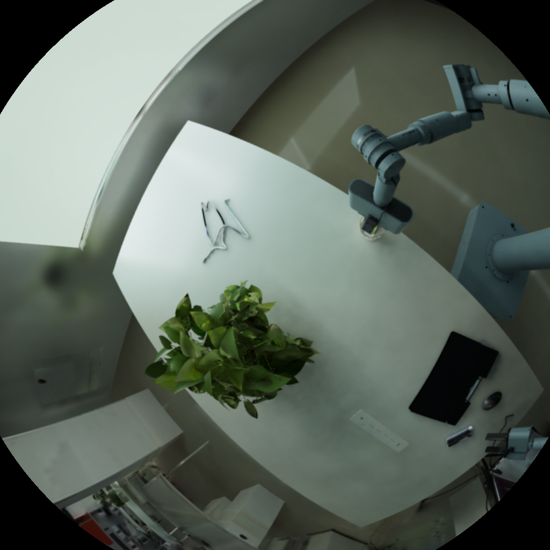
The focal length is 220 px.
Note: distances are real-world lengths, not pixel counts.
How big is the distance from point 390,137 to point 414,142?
0.176 ft

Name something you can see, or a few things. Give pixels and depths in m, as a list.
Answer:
- green potted plant (258, 365): 0.555 m
- white power strip (396, 442): 0.597 m
- black folder (450, 398): 0.523 m
- bent wire (202, 205): 0.931 m

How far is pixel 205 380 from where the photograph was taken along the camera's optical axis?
491 mm

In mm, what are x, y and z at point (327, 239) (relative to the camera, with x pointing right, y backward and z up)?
(180, -732, 123)

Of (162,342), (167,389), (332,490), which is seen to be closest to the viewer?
(167,389)

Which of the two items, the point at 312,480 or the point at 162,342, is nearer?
the point at 162,342

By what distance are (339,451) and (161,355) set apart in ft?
2.626

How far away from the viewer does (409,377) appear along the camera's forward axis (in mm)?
610

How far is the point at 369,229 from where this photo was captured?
498 millimetres

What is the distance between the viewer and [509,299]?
708mm

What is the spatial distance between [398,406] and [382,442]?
0.610 ft

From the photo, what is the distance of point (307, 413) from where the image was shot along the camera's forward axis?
74.5 cm

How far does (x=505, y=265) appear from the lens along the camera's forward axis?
2.158 ft

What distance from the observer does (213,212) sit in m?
0.917

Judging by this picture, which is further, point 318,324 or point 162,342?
point 318,324

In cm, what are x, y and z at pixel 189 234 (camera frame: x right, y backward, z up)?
(-40.4, -97.0, 18.9)

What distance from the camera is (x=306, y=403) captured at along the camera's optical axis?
748 millimetres

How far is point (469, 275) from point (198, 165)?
151.0 cm
